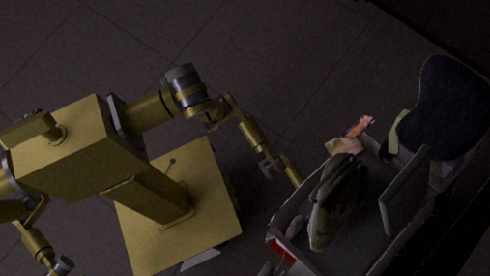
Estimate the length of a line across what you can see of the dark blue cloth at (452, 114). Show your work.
Physical size ≈ 19.6 cm
Edges: (418, 99), (487, 130)
Apparent size = sqrt((487 - 418)^2 + (130 - 99)^2) = 76 px
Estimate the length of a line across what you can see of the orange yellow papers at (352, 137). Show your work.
Physical size ≈ 7.2 cm
Edges: (347, 129), (361, 149)
Apparent size = sqrt((361 - 347)^2 + (149 - 129)^2) = 24 px
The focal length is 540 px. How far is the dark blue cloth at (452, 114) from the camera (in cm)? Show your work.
Depth = focal length * physical size / apparent size = 540 * 19.6 / 76 = 139.3 cm
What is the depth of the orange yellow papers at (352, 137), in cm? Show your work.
Depth = focal length * physical size / apparent size = 540 * 7.2 / 24 = 162.0 cm
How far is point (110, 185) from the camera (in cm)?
182.6
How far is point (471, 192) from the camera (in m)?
2.452
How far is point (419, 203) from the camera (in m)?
1.461
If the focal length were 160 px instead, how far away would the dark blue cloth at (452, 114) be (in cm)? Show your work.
Depth = focal length * physical size / apparent size = 160 * 19.6 / 76 = 41.3 cm
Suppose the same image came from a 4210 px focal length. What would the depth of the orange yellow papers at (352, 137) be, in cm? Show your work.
Depth = focal length * physical size / apparent size = 4210 * 7.2 / 24 = 1263.0 cm
